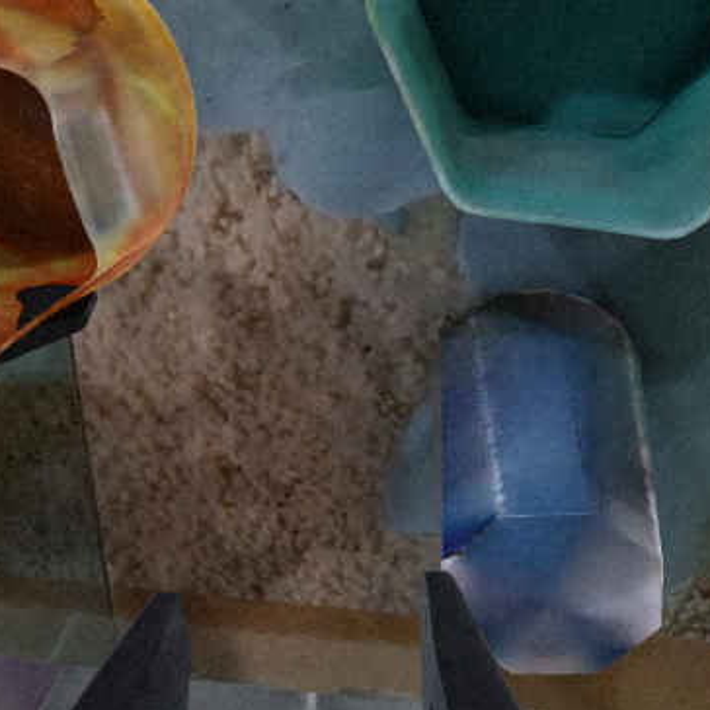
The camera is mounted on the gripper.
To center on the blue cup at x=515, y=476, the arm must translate right.
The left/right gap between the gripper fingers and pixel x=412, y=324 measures 2.6 cm right.
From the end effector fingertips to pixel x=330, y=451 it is 25.7 cm.
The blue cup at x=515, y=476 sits 24.7 cm from the camera.
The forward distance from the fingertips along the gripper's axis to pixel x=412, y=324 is 20.5 cm.
